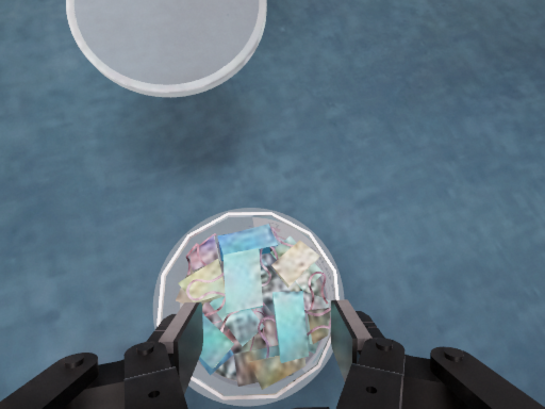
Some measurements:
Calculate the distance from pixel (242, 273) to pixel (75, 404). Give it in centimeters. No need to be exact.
10 cm

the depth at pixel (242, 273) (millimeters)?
180 mm

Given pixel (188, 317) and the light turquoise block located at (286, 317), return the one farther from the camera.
the light turquoise block located at (286, 317)

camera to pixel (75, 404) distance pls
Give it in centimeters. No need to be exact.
9 cm

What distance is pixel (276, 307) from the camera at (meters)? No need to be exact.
0.17 m

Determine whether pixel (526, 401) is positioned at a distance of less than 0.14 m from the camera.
yes

